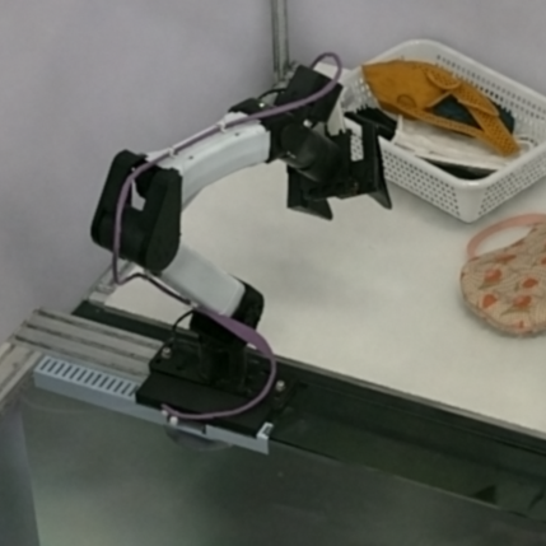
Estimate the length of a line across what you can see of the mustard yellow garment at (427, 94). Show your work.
Actual size ≈ 23.5 cm
Edges: (361, 69), (502, 123)
Size in pixels = √((502 - 361)² + (123 - 69)²) = 151 px
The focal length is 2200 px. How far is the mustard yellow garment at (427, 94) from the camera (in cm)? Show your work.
Depth = focal length × actual size / size in pixels = 2200 × 23.5 / 151 = 342.4 cm
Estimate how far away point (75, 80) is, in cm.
301.8
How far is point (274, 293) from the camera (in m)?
3.142
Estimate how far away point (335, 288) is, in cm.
315.8
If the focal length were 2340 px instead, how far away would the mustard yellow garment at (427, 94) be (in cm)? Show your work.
Depth = focal length × actual size / size in pixels = 2340 × 23.5 / 151 = 364.2 cm
